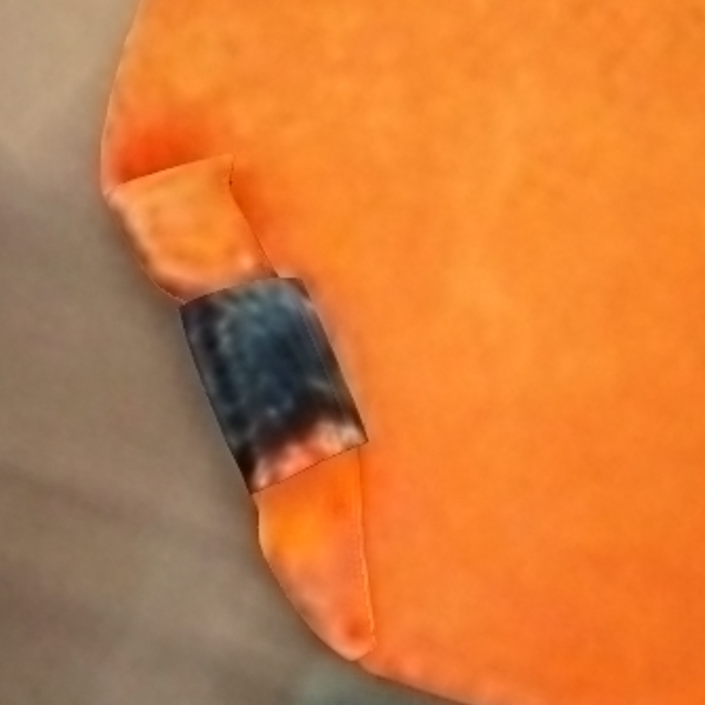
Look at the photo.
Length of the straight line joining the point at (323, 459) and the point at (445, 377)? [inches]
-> 1 inch
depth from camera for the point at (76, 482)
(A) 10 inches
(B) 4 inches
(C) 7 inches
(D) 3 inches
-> (B) 4 inches
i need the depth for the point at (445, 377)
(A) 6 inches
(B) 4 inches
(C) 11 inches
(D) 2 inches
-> (B) 4 inches
